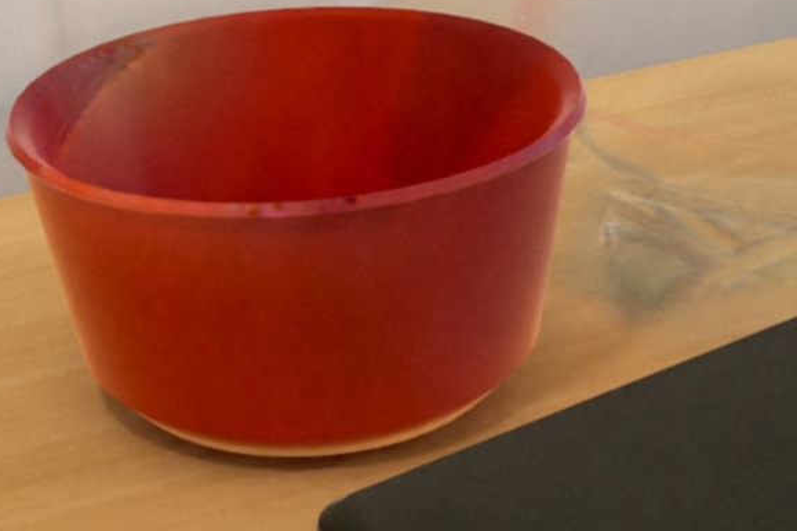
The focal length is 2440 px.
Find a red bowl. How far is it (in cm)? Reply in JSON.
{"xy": [324, 185], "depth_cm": 48.6}
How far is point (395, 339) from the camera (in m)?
0.404
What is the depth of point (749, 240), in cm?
49.7
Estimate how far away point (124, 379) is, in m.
0.422
